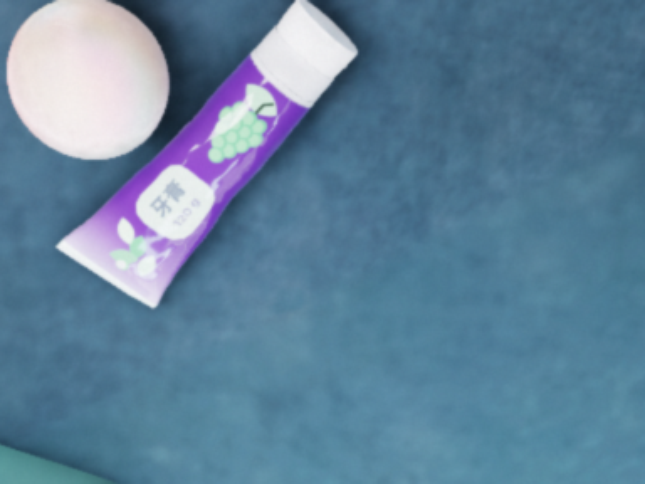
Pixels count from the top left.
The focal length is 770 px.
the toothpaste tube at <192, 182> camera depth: 0.333 m
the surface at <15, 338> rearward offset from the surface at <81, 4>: 0.100 m
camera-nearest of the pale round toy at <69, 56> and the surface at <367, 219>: the pale round toy at <69, 56>
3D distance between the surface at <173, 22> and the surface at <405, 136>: 0.114 m
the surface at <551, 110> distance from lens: 0.344 m
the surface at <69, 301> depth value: 0.385 m
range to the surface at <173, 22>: 0.335 m
